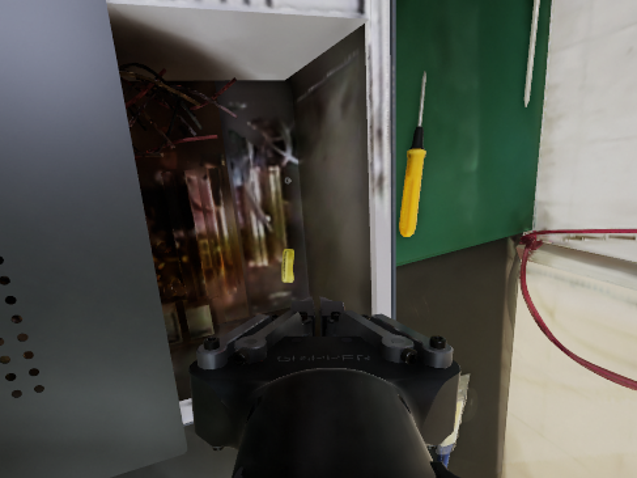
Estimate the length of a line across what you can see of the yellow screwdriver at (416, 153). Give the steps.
Physical size ~ 17.1 cm
Edge pixels: (407, 236), (425, 73)
Size in pixels = sqrt((425 - 407)**2 + (236 - 73)**2) = 164 px
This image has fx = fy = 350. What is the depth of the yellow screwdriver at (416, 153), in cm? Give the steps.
Depth = focal length * physical size / size in pixels = 350 * 17.1 / 164 = 36.5 cm
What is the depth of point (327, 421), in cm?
7.1
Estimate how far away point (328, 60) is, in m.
0.246
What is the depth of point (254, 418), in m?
0.087
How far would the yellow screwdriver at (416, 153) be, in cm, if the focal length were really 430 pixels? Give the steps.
Depth = focal length * physical size / size in pixels = 430 * 17.1 / 164 = 44.8 cm
